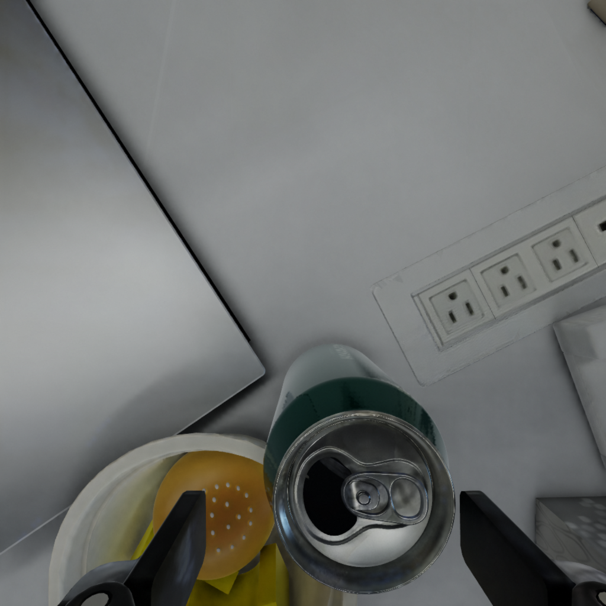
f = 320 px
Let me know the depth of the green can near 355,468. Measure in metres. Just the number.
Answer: 0.097
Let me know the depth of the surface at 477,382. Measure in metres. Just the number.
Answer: 0.214
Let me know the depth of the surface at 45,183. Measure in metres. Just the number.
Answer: 0.190
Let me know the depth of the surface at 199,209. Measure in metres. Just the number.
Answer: 0.217
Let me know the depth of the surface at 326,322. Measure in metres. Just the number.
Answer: 0.216
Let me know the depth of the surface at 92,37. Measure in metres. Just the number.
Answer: 0.218
